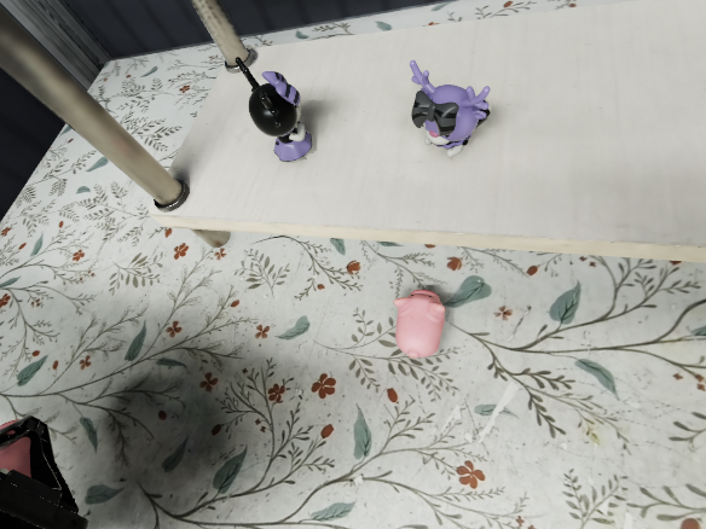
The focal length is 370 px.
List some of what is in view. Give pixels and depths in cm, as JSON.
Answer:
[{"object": "pink plastic toy", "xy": [426, 313], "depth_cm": 23.4}, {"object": "purple plastic toy", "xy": [440, 111], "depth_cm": 20.6}]

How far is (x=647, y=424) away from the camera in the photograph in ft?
0.668

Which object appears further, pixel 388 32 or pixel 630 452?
pixel 388 32

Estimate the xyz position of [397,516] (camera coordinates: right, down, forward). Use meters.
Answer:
(0.025, 0.146, 0.212)

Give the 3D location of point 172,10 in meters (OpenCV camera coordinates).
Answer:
(-0.260, -0.366, 0.534)

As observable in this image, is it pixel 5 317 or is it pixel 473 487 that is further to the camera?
pixel 5 317

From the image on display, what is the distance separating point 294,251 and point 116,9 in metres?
0.524

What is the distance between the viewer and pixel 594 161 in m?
0.212

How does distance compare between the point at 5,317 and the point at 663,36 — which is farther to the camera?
the point at 5,317

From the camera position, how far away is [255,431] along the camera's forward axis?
0.833ft

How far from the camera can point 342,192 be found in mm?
248

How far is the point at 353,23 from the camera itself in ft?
1.475

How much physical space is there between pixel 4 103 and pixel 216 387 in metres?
0.556

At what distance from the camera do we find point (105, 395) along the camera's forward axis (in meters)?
0.297

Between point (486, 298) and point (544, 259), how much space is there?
0.163ft

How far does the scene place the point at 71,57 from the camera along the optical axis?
1.851ft

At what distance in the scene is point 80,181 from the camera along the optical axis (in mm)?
442

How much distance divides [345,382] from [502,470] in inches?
4.21
